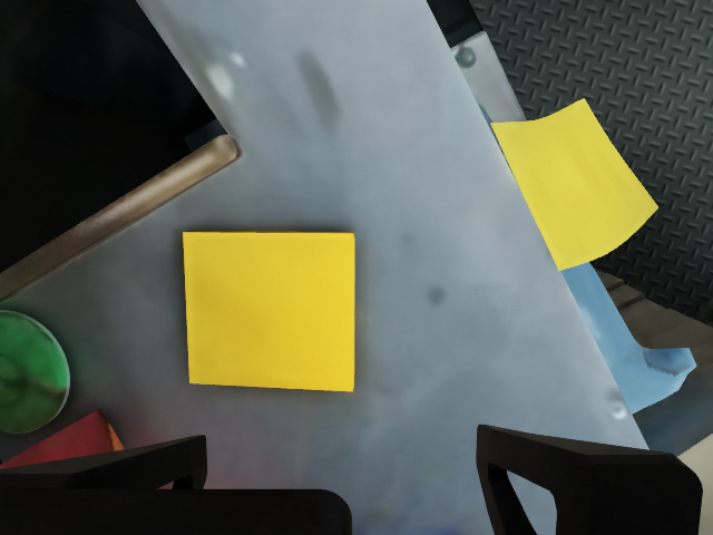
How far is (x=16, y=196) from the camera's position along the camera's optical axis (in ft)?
1.31

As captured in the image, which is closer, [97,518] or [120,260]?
[97,518]

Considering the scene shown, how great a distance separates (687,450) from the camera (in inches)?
12.44

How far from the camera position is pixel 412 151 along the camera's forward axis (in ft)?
0.78

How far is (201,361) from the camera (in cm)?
25.6

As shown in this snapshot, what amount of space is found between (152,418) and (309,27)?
21.2cm

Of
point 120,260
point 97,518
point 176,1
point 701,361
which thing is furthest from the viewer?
point 701,361

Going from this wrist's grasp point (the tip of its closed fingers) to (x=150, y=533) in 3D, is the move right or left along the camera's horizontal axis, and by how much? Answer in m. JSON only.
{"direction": "left", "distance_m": 0.028}

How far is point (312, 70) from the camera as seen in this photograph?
0.24 meters

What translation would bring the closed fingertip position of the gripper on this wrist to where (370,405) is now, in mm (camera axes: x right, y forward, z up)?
(12, 90, -10)

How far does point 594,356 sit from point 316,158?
0.16 m

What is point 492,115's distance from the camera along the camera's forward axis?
0.64 m

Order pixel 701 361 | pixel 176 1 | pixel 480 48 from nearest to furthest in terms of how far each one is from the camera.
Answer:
1. pixel 176 1
2. pixel 701 361
3. pixel 480 48

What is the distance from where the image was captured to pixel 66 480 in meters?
0.09

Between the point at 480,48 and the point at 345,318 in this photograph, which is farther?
the point at 480,48

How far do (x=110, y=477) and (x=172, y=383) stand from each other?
0.17 metres

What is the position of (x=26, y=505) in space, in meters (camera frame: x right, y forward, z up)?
(-0.056, 0.088, -0.041)

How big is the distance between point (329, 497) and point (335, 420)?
178mm

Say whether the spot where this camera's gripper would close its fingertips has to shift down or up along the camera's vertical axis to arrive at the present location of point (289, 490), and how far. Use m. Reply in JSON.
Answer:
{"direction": "up", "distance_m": 0.021}

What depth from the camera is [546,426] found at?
0.827 feet

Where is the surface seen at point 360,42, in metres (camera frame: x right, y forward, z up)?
(0.002, 0.233, 0.102)

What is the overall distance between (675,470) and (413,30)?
200mm

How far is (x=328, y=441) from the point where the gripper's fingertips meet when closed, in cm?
10.0

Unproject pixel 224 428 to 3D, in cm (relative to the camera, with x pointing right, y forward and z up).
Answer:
(-6.9, 26.9, -8.4)

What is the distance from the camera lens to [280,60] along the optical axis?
0.779 ft

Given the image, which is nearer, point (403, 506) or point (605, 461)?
point (605, 461)

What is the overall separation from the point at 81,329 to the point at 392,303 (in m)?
0.16
